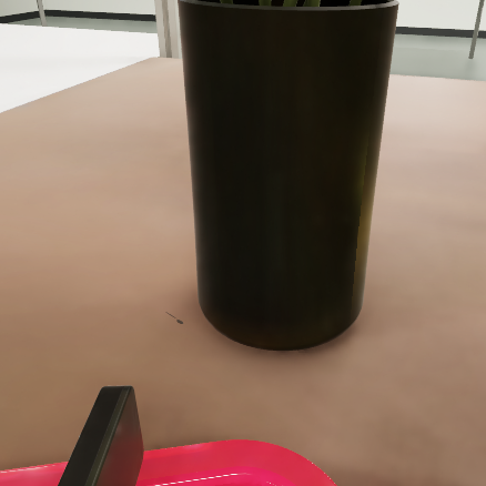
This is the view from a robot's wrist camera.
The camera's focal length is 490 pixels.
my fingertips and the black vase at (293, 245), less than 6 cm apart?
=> no
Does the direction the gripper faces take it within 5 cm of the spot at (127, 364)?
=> no
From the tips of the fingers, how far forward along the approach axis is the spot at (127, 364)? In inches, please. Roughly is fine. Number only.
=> 4
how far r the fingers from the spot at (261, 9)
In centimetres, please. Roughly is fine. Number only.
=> 13
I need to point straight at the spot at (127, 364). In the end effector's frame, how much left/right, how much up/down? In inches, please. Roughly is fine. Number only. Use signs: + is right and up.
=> [-3, -3]
